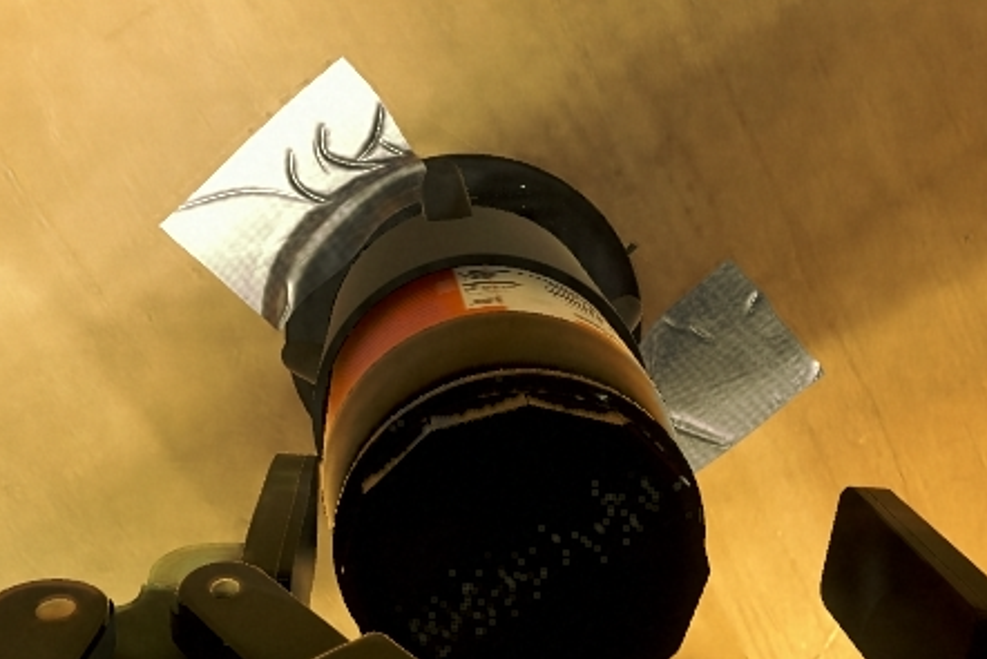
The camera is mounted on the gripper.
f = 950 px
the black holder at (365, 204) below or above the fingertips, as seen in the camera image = above
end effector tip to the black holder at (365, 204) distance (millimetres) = 122
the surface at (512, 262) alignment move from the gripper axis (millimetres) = left by 3, up by 29
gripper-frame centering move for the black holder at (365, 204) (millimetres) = left by 37, up by 32
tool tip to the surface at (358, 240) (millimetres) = 117
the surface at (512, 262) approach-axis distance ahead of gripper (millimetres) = 52
